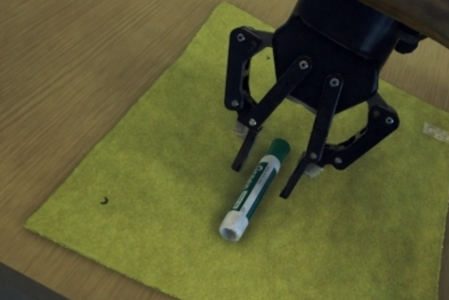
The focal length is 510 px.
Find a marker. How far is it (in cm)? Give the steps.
Pixel: (262, 181)
Edge pixels: (241, 192), (259, 203)
Span in pixels = sqrt((259 - 241)^2 + (203 - 192)^2) = 21 px
Actual span ≈ 1.7 cm
Distance from the camera = focal length * actual span / span in pixels = 510 * 1.7 / 21 = 41.3 cm
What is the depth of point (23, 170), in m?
0.376
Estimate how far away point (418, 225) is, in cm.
48.8
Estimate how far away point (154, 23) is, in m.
0.525
